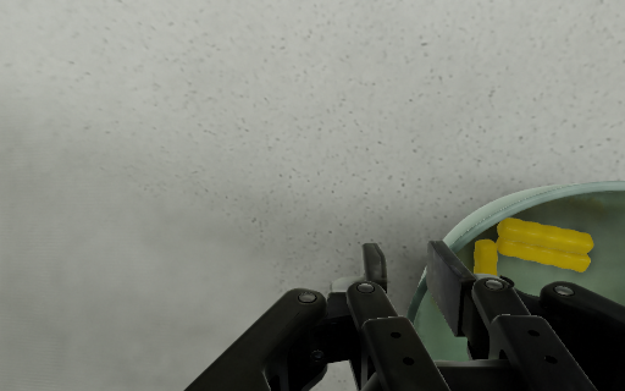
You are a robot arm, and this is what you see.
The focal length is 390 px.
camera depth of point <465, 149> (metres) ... 0.244
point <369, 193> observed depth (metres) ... 0.260
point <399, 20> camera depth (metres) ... 0.226
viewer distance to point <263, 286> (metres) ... 0.292
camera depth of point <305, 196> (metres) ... 0.266
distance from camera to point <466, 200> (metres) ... 0.254
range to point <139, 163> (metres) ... 0.272
